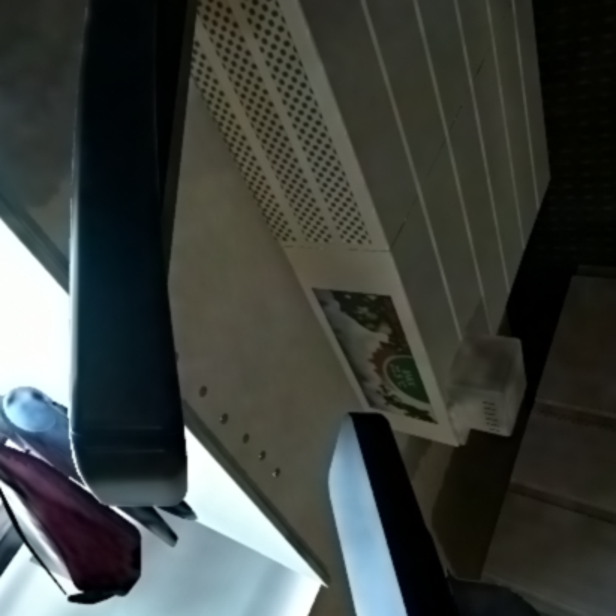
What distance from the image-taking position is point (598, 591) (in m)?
0.804

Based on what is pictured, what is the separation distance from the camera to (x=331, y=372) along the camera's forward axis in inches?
25.44

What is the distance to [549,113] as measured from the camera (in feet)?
3.143

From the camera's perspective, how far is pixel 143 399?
0.286ft

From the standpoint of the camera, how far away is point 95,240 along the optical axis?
100 mm

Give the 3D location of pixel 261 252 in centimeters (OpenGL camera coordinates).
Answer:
(-5.6, 5.2, -51.0)

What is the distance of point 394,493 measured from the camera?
0.085m

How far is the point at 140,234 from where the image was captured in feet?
0.335

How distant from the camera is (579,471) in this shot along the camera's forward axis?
2.986 feet

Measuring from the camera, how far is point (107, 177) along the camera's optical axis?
0.108 meters
